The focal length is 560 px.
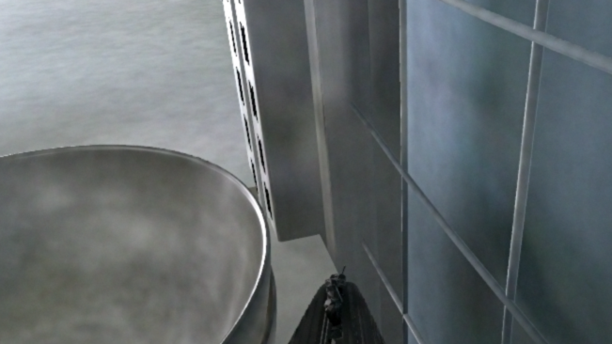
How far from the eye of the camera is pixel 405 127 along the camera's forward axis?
16.4 cm

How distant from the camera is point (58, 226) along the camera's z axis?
187 millimetres

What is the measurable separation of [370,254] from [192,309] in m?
0.089

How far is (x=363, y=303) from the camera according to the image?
92 mm

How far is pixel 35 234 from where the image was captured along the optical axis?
186 mm

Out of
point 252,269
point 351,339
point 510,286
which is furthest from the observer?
point 252,269

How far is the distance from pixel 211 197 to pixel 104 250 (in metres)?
0.045

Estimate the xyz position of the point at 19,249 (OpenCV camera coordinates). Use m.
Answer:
(-0.090, 0.025, 0.184)

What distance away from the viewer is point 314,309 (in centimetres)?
9.0

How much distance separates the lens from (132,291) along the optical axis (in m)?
0.180

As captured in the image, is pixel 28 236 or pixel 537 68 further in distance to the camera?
pixel 28 236

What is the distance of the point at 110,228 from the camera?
188 millimetres

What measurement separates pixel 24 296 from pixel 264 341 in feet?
0.311

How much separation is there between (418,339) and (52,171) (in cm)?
13.3

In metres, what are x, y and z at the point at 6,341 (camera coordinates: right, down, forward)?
(-0.087, 0.050, 0.171)

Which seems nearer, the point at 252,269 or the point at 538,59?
the point at 538,59

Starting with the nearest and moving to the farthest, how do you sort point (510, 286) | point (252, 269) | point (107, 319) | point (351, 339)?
point (351, 339) < point (510, 286) < point (252, 269) < point (107, 319)

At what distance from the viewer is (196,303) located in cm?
16.8

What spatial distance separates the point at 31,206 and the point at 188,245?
0.174 feet

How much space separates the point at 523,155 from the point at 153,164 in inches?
4.65

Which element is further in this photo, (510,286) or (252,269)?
(252,269)

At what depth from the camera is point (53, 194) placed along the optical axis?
0.186 metres

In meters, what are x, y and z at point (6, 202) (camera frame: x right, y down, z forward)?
(-0.094, 0.010, 0.183)
